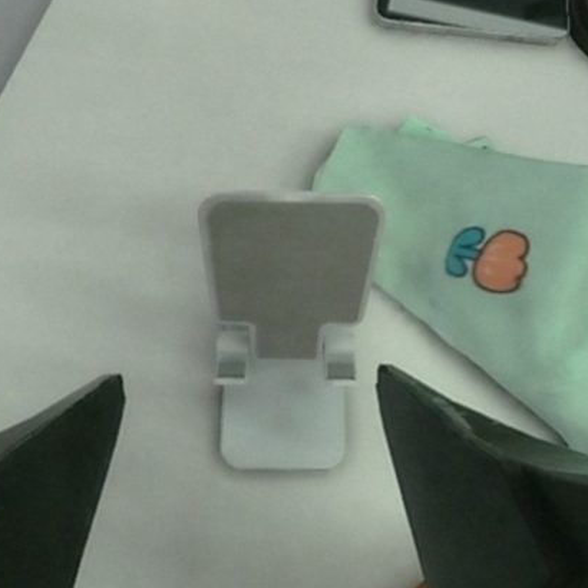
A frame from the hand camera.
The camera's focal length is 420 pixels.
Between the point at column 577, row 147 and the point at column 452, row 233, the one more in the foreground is the point at column 452, row 233.
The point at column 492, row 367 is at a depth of 239 mm.
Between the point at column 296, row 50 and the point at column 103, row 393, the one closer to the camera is the point at column 103, row 393.
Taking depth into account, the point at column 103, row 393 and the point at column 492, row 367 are 200 mm apart.
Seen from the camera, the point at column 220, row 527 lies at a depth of 231 mm.
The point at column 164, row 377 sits 244 mm from the camera.
